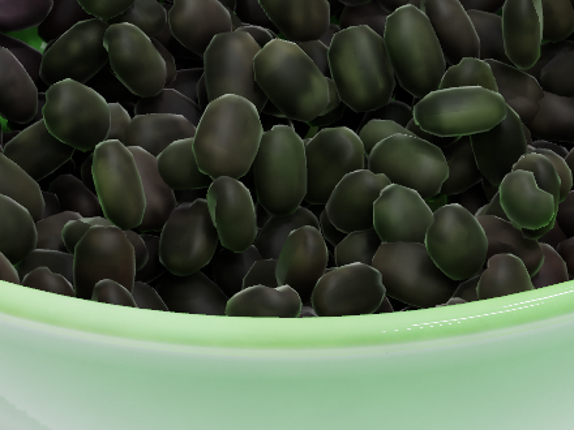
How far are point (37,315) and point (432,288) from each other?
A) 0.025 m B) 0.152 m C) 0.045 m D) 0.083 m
D) 0.083 m

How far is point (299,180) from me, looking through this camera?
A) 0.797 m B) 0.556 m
B) 0.556 m

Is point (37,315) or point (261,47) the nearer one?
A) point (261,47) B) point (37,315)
B) point (37,315)

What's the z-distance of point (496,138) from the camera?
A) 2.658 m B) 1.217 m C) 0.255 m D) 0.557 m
D) 0.557 m

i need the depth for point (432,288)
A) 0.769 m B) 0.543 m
B) 0.543 m

